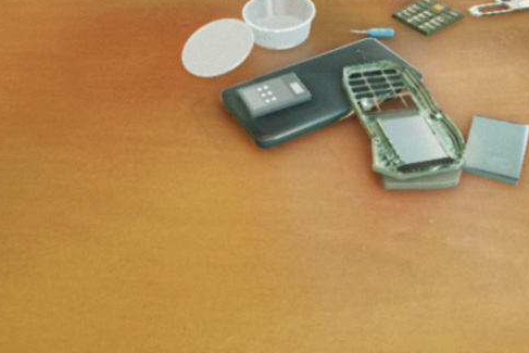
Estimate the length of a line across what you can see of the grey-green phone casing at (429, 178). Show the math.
Actual span ≈ 5.6 cm
Edge pixels: (381, 182), (459, 177)
Apparent span = √((459 − 381)² + (182 − 177)²) = 78 px
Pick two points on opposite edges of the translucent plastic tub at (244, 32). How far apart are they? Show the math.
Actual span ≈ 13.9 cm
Edge pixels: (182, 57), (314, 6)
Apparent span = √((314 − 182)² + (57 − 6)²) = 142 px
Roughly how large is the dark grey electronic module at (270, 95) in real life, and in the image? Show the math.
Actual span ≈ 5.4 cm
Edge pixels: (243, 104), (302, 85)
Apparent span = √((302 − 243)² + (104 − 85)²) = 62 px
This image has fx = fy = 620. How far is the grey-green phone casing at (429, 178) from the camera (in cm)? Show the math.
Distance = focal length × actual span ÷ apparent span = 620 × 5.6 ÷ 78 = 44.5 cm
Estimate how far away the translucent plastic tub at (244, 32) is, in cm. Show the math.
Distance = focal length × actual span ÷ apparent span = 620 × 13.9 ÷ 142 = 60.7 cm
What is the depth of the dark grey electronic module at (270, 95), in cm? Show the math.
Distance = focal length × actual span ÷ apparent span = 620 × 5.4 ÷ 62 = 54.0 cm
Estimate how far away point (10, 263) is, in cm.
43.5
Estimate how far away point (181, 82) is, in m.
0.58
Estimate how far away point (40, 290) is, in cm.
41.6
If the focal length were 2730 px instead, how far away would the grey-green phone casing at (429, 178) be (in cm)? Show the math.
Distance = focal length × actual span ÷ apparent span = 2730 × 5.6 ÷ 78 = 196.0 cm
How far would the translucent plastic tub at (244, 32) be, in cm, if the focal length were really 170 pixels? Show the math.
Distance = focal length × actual span ÷ apparent span = 170 × 13.9 ÷ 142 = 16.6 cm
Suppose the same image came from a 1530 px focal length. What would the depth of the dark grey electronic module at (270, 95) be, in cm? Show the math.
Distance = focal length × actual span ÷ apparent span = 1530 × 5.4 ÷ 62 = 133.3 cm
